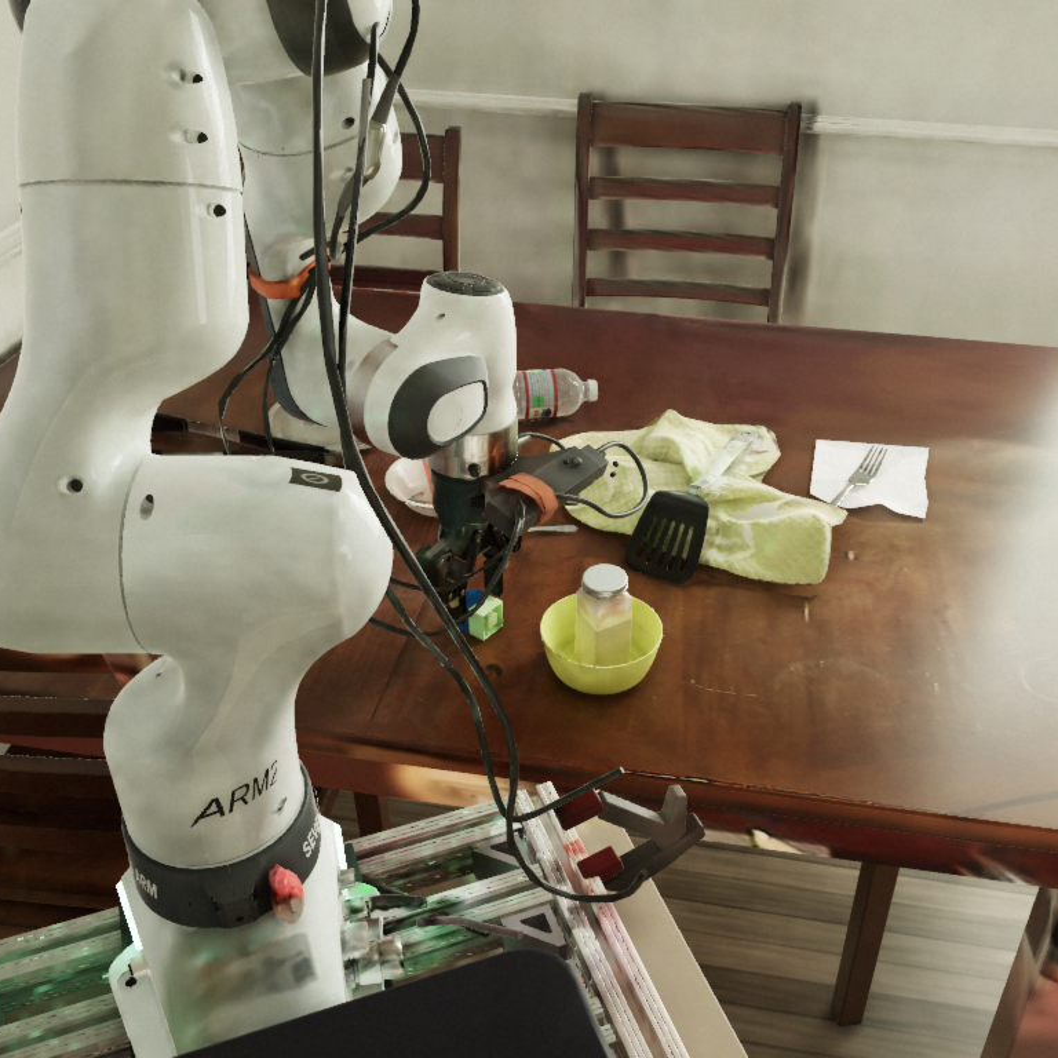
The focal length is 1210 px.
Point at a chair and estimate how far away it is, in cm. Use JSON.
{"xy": [631, 127], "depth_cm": 226.7}
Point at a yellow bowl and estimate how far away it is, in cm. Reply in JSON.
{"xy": [555, 634], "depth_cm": 122.2}
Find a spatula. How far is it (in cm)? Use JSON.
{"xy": [686, 503], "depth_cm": 134.5}
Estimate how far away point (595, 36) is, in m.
2.25
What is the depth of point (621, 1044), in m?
0.81
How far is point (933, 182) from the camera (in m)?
2.29
